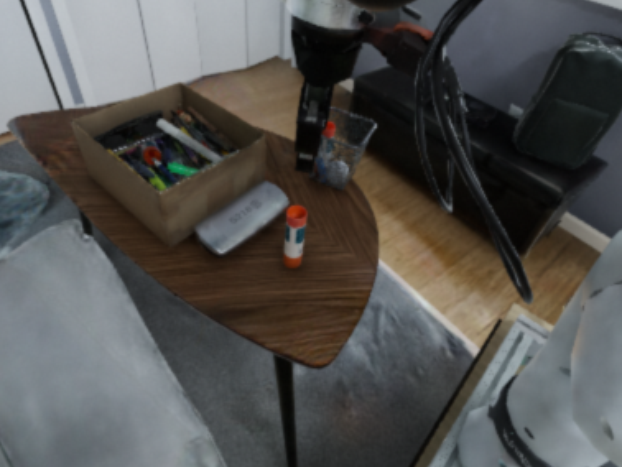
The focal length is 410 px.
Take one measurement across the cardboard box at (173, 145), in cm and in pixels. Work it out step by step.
True span ≈ 22.9 cm
Edges: (110, 193), (224, 108)
Span in the image = √((224 − 110)² + (193 − 108)²) = 142 px
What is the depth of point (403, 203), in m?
2.167
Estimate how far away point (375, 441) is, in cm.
88.4
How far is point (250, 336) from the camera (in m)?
0.512
